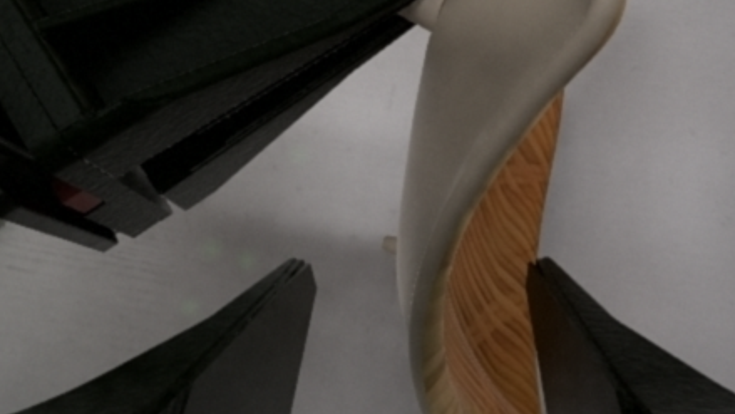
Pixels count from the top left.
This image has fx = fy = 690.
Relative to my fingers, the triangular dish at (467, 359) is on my right.
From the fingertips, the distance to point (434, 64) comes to 4 cm.
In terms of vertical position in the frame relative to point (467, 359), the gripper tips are further up.
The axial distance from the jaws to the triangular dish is 2 cm.
